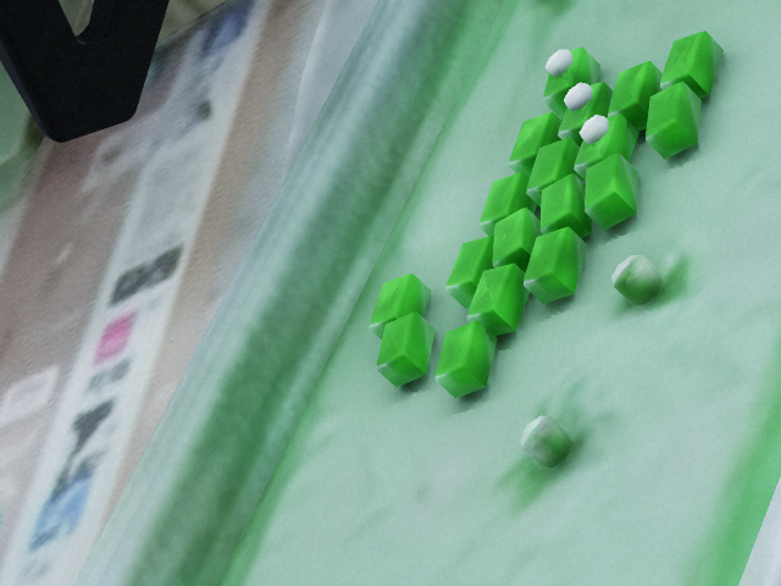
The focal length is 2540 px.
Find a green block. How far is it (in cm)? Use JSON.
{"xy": [616, 192], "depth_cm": 55.6}
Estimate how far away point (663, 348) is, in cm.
52.3
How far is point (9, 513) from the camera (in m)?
0.68
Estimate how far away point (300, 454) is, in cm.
59.4
